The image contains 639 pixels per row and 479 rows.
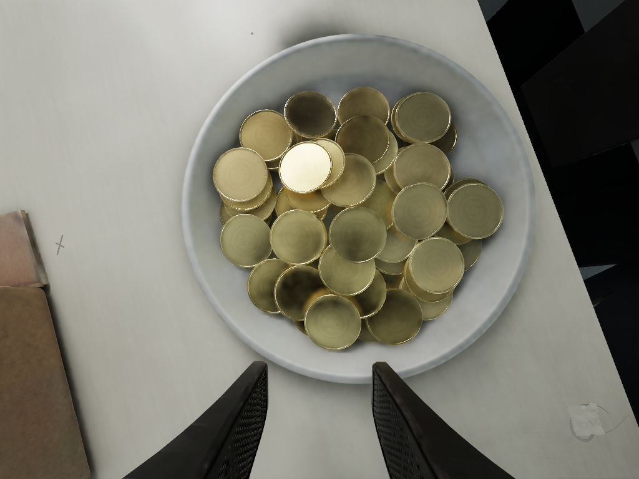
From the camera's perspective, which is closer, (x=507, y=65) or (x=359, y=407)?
(x=359, y=407)

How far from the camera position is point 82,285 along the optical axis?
0.14 metres

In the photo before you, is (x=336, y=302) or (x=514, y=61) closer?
(x=336, y=302)

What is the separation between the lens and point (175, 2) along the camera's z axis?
15.0cm

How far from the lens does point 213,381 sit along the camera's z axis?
0.14m

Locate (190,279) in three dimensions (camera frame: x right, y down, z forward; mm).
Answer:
(-85, 26, 141)

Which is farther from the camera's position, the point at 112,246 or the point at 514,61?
the point at 514,61

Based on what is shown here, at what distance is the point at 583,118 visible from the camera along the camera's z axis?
0.571 ft

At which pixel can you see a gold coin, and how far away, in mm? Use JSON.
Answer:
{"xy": [390, 268], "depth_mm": 130}

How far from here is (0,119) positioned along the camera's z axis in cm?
14.9

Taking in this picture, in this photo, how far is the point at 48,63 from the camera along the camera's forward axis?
15.0cm

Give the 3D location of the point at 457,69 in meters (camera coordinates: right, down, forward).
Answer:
(0.079, -0.098, 0.124)

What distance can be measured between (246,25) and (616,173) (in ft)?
1.33

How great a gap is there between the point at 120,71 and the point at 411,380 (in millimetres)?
283

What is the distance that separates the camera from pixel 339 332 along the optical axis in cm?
12.6

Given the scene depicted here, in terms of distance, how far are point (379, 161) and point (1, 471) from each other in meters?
0.25

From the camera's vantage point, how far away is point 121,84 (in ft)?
0.48

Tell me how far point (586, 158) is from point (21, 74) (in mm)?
550
